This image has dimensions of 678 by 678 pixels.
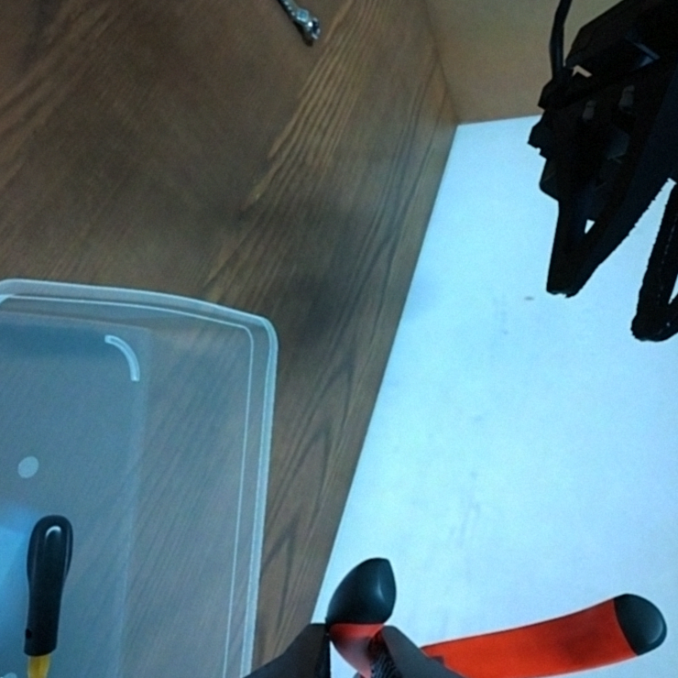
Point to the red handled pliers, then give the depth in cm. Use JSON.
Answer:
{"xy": [611, 630], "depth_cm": 14.3}

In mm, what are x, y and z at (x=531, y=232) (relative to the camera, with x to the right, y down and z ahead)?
(268, -149, 784)

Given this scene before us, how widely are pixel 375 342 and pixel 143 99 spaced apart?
16.69 inches

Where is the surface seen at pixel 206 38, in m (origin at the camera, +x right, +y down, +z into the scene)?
(-0.099, -0.224, 0.418)

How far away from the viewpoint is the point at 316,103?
22.00 inches

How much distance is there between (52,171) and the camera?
318mm

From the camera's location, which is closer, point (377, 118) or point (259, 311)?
point (259, 311)

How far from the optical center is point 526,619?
1.796 feet

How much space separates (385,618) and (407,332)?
663 millimetres

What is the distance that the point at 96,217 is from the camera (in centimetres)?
34.6

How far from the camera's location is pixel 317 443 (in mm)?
607

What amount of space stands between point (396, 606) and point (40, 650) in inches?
15.03

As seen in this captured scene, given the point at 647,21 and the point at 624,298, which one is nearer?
the point at 647,21

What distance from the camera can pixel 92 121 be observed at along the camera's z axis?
338mm

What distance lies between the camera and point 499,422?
2.164ft

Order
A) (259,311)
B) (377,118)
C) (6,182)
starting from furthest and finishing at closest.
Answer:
(377,118)
(259,311)
(6,182)

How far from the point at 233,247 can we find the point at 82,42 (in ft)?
0.582

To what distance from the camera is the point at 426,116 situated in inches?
32.50

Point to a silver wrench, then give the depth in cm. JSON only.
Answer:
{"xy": [311, 29], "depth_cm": 51.8}
